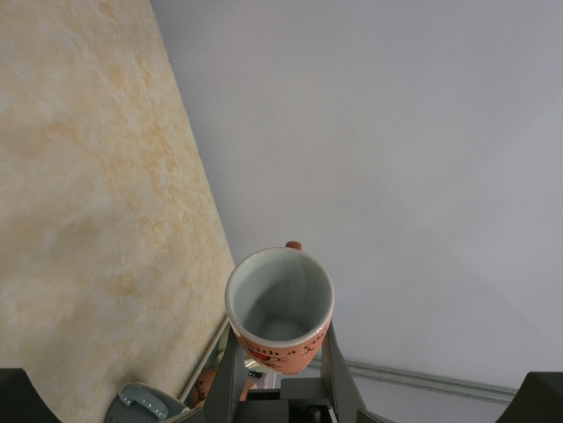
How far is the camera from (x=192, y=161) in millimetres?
504

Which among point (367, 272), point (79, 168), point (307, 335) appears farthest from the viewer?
point (367, 272)

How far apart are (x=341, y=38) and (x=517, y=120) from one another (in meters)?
0.27

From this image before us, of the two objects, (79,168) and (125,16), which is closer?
(79,168)

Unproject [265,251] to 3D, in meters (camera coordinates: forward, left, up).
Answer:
(0.197, 0.011, -0.029)

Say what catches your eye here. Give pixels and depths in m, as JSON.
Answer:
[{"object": "dark green tray", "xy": [213, 355], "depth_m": 0.574}]

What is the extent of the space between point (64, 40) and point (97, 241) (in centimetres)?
21.7

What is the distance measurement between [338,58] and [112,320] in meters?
0.47

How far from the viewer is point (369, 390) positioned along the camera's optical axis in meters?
0.78

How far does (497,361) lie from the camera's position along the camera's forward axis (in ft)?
2.18

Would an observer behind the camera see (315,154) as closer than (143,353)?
No

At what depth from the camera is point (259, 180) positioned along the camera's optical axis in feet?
1.81

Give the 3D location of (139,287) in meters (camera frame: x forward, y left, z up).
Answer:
(0.390, 0.200, -0.107)

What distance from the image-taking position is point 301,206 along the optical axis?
56.0 cm

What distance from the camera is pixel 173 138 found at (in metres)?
0.45

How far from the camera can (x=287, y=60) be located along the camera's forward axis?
418 mm

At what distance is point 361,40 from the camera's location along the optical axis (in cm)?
38.1

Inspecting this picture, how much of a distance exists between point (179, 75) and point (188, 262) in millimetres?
326
